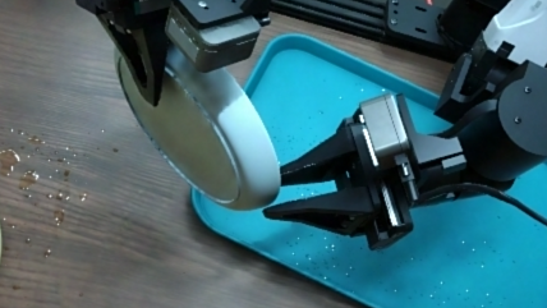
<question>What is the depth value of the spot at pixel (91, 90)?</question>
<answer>Around 676 mm.</answer>
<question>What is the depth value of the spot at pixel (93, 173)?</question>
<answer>Around 624 mm.</answer>
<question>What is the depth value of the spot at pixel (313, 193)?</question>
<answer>Around 673 mm.</answer>
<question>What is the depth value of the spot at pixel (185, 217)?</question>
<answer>Around 623 mm.</answer>
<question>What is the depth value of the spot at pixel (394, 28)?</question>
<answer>Around 805 mm.</answer>
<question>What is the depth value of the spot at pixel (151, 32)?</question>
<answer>Around 394 mm.</answer>
